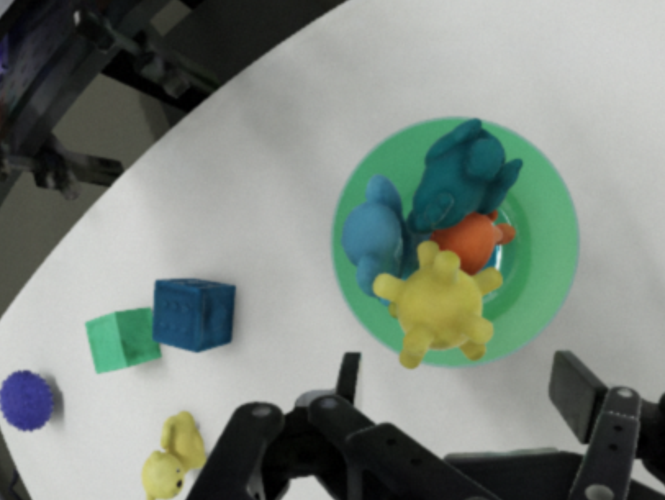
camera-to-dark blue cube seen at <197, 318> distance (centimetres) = 33
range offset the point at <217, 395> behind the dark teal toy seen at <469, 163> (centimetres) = 17
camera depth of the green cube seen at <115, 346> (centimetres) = 36
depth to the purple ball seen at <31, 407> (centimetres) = 42
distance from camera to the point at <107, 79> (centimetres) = 151
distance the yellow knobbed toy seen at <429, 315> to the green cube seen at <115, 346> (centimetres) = 31
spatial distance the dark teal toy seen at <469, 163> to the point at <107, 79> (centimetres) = 178
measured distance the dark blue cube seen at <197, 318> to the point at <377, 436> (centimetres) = 27
